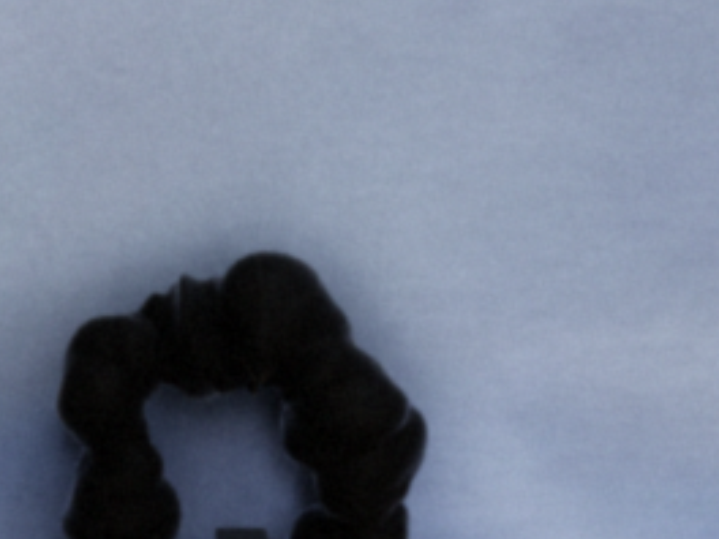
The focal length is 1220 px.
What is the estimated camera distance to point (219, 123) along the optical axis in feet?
0.698

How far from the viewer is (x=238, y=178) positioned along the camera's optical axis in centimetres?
21.4

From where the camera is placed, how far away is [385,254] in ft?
0.719

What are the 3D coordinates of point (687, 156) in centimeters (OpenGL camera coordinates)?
(5.6, 1.9, -22.5)

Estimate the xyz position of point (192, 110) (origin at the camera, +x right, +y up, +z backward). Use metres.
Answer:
(-0.029, 0.028, -0.212)

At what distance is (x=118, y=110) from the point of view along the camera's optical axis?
21.1 cm

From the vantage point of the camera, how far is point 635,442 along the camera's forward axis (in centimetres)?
23.0

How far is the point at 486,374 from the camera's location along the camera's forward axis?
0.224 m

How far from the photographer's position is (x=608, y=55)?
0.222 metres

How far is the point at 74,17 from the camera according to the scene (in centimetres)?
20.9

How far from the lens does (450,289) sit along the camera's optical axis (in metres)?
0.221

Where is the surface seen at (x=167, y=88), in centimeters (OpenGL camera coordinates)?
(-3.4, 3.2, -21.1)
